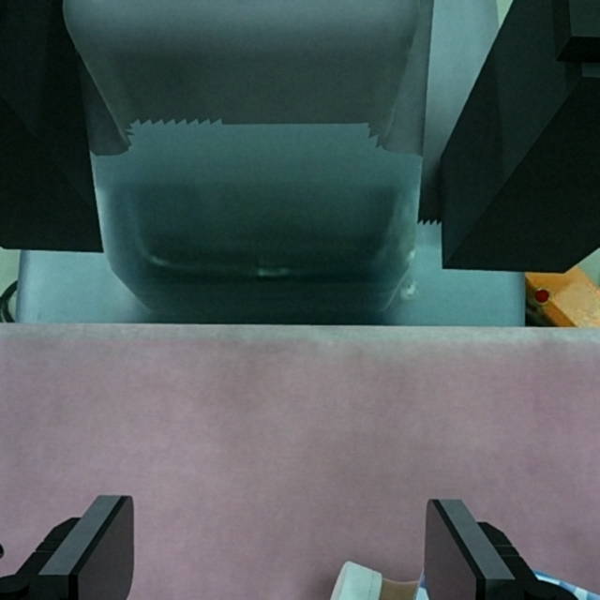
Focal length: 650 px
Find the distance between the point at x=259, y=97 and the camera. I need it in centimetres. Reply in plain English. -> The camera is 42.3 cm from the point at x=259, y=97.
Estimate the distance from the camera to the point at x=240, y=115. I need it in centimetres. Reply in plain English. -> Its depth is about 44.5 cm.
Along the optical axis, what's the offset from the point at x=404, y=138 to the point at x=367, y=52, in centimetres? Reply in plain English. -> Something like -13.5 cm.
